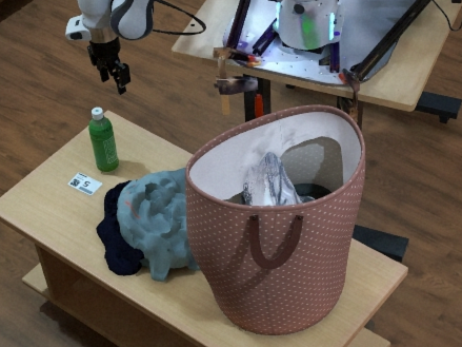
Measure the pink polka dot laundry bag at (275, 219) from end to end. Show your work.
Physical size ~ 53.3 cm
Edge pixels: (275, 112), (275, 336)
Apparent size = 336 - 112 = 224 px
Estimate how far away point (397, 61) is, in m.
2.64
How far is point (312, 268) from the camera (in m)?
2.24
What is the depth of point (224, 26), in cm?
277.1
